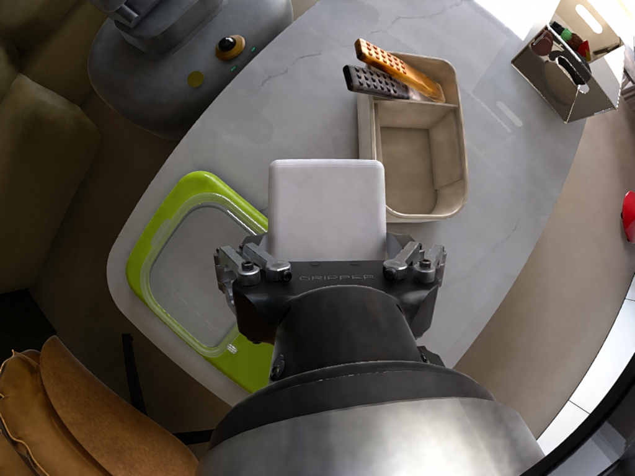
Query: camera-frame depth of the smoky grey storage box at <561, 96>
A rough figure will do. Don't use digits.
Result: Thirty-seven centimetres
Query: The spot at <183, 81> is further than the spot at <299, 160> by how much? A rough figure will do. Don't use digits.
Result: Thirty centimetres
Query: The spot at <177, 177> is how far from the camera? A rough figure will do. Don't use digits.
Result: Forty-one centimetres
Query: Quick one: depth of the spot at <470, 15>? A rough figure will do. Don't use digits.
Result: Forty-one centimetres
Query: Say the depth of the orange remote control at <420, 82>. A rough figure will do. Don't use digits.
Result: Thirty-two centimetres
